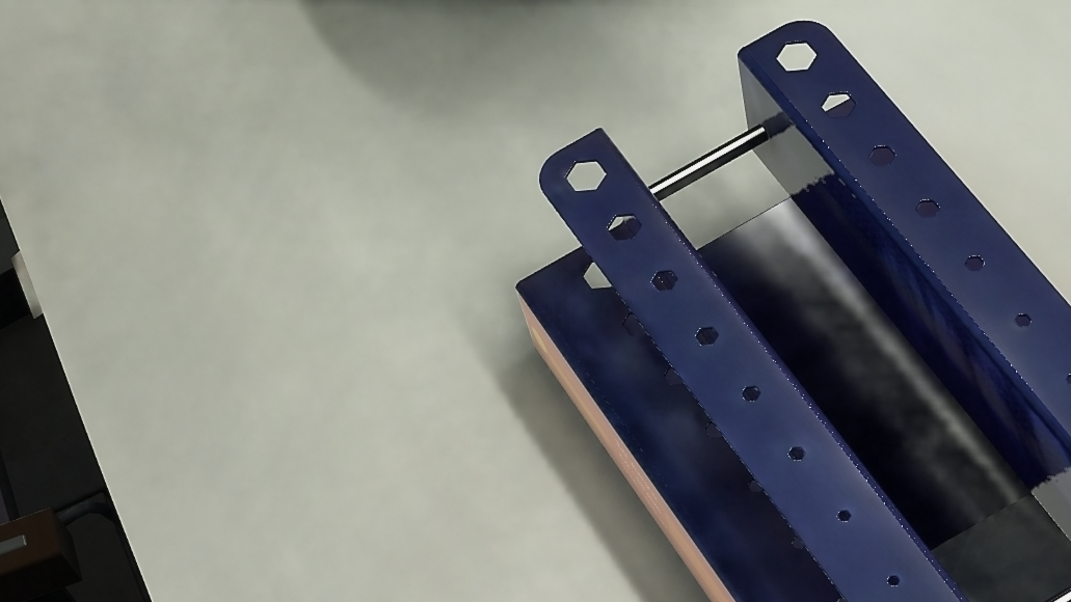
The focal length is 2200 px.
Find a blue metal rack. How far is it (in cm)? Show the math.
Position in the image: (938, 344)
Endpoints: (664, 534), (1041, 272)
Size in the image = √((1041 - 664)² + (534 - 272)²) = 459 px
Real size ≈ 12.5 cm
Distance = focal length · real size / size in the image = 2200 · 12.5 / 459 = 59.9 cm
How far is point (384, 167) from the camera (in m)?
0.716
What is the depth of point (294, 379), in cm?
67.2
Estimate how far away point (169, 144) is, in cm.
71.9
